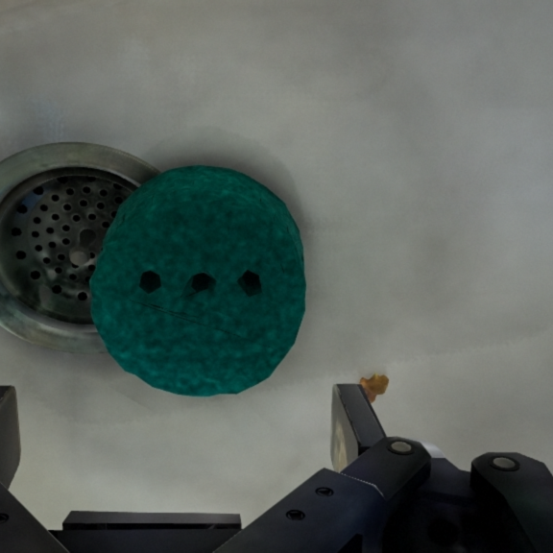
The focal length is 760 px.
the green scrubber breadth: 0.089m
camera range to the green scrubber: 0.309m
